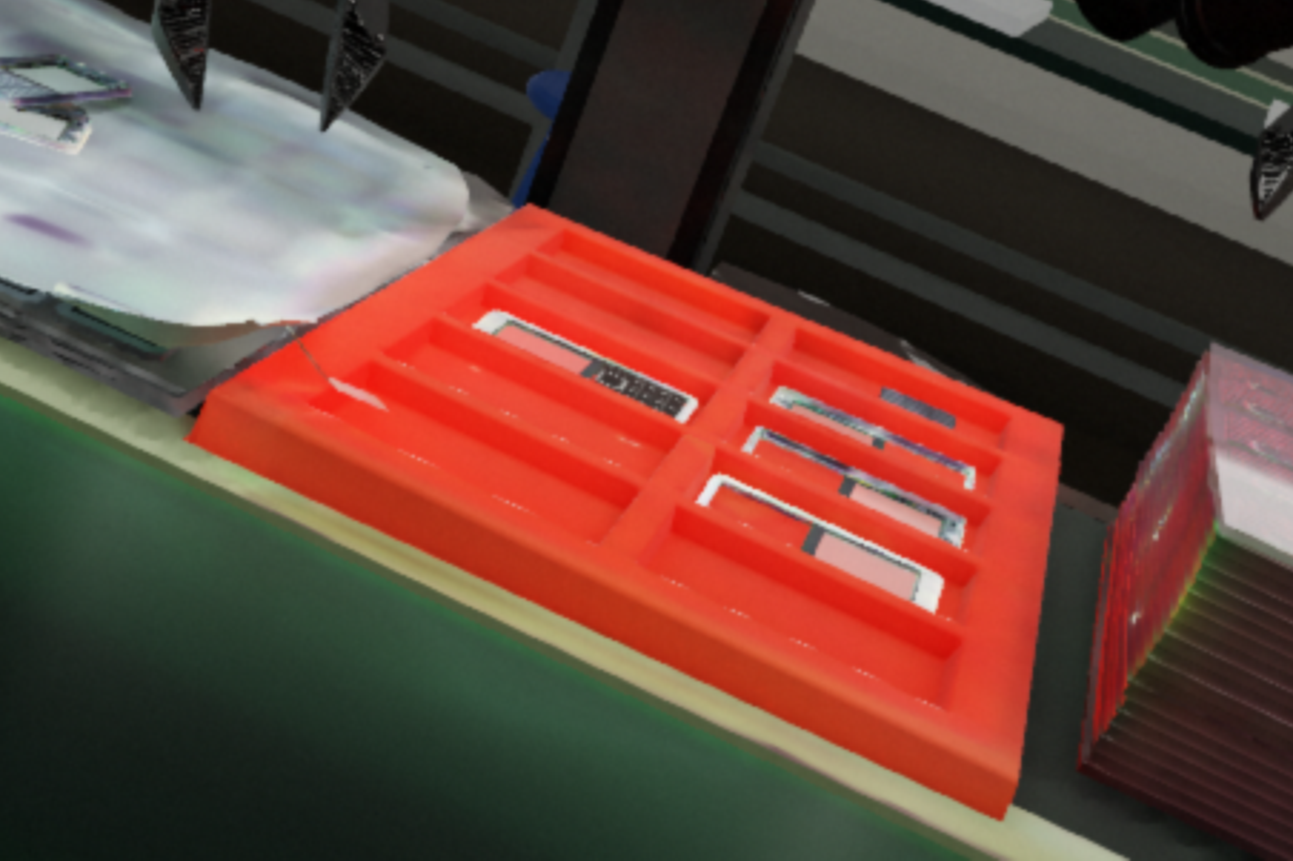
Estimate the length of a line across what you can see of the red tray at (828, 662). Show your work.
Real size ≈ 37.6 cm
Edges: (352, 306), (1037, 626)
Size in pixels = √((1037 - 352)² + (626 - 306)²) = 756 px
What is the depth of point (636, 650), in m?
0.84
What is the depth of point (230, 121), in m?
1.19
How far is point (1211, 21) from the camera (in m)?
1.34
